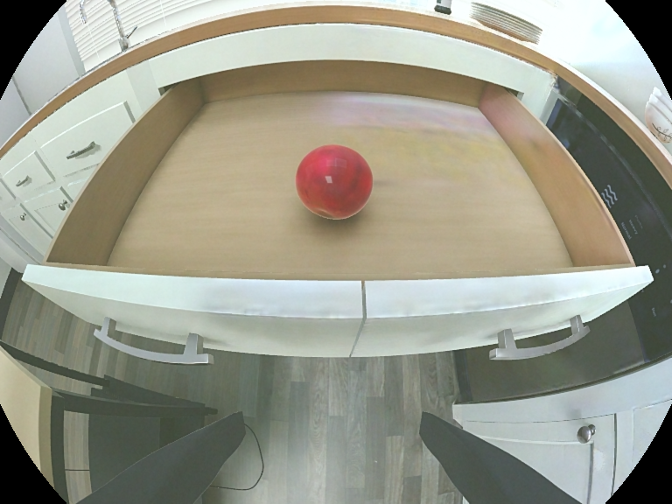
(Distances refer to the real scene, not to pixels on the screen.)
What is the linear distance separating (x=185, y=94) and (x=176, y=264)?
15.07 inches

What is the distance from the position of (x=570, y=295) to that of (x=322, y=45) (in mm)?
428

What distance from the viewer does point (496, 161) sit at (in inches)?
13.95

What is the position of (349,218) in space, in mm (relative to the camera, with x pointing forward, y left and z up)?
(279, -15, 37)

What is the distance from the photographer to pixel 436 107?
44.8 centimetres

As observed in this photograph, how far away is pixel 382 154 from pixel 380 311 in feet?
0.95

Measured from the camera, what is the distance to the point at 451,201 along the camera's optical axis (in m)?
0.30

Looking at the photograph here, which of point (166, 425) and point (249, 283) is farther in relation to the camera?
point (166, 425)

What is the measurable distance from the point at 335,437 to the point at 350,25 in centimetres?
106.0

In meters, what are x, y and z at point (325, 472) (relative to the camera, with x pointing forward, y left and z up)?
(0.631, 0.034, -0.748)

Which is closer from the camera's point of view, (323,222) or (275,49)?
(323,222)

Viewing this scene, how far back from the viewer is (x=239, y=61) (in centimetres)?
30.9

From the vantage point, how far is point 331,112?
0.41 meters

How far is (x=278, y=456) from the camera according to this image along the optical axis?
660mm

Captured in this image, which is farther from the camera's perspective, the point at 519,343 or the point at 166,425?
the point at 166,425

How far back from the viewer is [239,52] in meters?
0.29

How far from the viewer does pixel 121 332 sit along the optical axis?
0.86 meters

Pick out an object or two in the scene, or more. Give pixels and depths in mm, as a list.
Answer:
- red apple (345, 185): 215 mm
